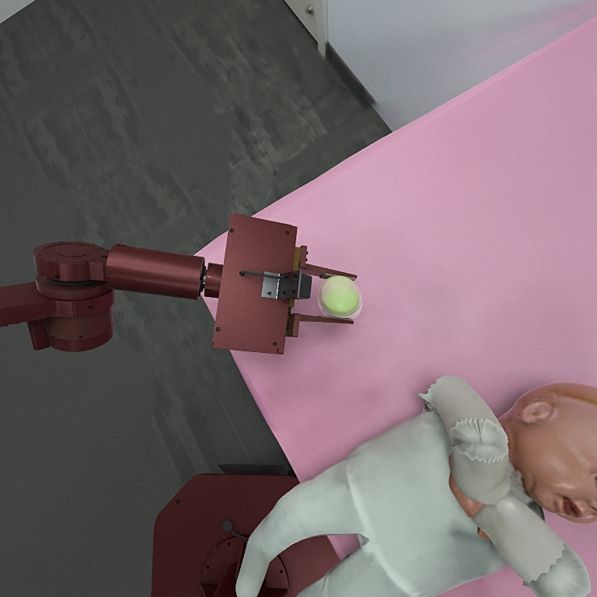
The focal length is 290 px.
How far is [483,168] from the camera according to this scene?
430mm

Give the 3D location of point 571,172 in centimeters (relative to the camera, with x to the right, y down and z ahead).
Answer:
(38.5, -17.8, 41.3)

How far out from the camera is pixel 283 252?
1.045 ft

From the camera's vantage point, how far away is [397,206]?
0.438 m

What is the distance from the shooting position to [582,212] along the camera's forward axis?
0.403 m

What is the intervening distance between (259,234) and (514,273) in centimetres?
35.0

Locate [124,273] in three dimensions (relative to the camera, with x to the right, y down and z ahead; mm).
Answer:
(-164, -24, 277)

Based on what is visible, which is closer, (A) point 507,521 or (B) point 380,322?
(A) point 507,521

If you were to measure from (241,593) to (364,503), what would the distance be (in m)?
0.163

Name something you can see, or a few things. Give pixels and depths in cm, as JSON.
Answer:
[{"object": "cream door", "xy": [310, 20], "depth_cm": 129.3}, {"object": "baby doll", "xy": [457, 466], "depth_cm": 29.1}]

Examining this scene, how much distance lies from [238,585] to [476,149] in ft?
2.095

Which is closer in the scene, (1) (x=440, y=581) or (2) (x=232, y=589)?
(1) (x=440, y=581)

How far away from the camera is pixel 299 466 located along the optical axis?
1.308 ft

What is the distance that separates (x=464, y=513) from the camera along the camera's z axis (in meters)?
0.302

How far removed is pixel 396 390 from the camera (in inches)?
15.66

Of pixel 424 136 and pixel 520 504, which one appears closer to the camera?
pixel 520 504

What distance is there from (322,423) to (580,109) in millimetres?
583

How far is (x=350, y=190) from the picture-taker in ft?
1.480
